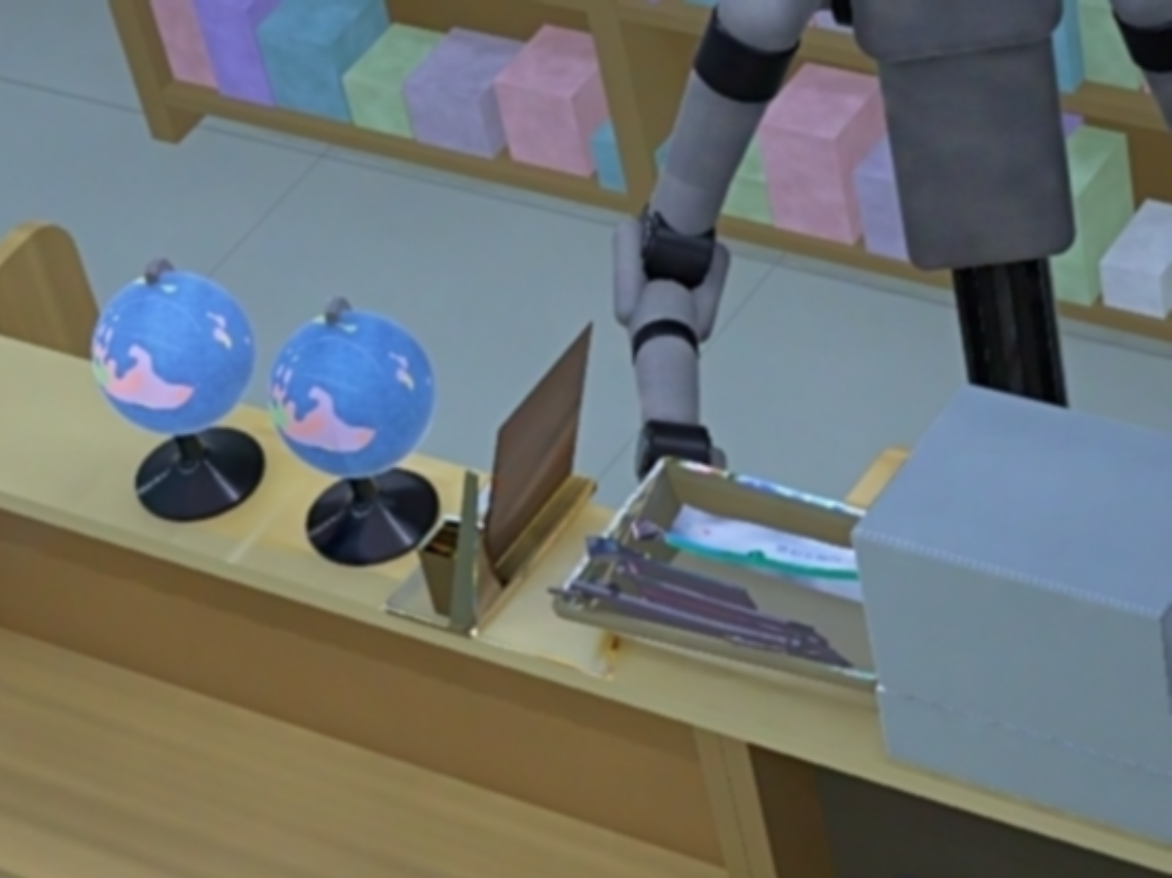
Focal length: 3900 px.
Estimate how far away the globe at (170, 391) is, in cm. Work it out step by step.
Actual span ≈ 13.2 cm
Edges: (116, 410), (255, 363)
Span in pixels = √((255 - 116)² + (410 - 363)²) = 147 px
Depth = focal length · actual span / span in pixels = 3900 · 13.2 / 147 = 350.2 cm
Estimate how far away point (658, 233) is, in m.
3.74
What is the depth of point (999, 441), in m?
3.08
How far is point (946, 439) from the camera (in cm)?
309.6
